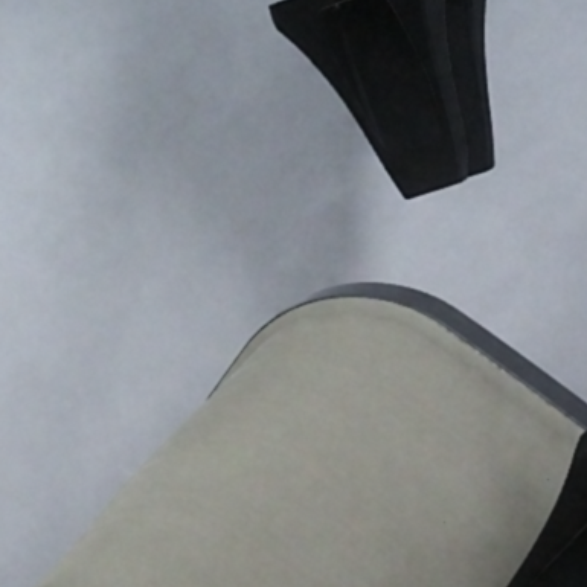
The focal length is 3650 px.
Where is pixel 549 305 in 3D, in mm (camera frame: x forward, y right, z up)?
(1286, 90, -4)

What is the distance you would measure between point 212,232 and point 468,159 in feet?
0.52

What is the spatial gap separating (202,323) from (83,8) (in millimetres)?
124

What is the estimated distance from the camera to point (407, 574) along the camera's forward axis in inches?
40.19

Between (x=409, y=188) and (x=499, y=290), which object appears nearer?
(x=409, y=188)

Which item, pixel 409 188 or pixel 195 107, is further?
pixel 195 107

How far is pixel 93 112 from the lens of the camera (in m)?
1.30

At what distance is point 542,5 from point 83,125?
0.17 metres

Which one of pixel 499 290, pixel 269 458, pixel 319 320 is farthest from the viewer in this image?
pixel 499 290

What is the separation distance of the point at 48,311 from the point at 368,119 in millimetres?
201

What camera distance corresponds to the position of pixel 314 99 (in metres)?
1.30

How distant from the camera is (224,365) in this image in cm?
128.6

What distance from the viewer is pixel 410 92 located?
113.0 centimetres

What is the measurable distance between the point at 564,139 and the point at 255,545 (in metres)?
0.34

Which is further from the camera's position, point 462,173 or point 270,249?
point 270,249

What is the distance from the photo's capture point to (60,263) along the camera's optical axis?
1.29m

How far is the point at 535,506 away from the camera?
1068 millimetres

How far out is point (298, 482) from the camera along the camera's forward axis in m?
1.03

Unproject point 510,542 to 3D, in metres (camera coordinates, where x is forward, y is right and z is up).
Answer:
(1.051, 0.062, -0.071)

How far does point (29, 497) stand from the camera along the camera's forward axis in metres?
1.28

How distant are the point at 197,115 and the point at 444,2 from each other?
19.7cm

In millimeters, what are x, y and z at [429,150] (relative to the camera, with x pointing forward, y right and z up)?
(1132, 42, 44)

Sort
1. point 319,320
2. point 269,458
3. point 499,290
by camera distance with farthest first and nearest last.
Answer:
point 499,290 → point 319,320 → point 269,458
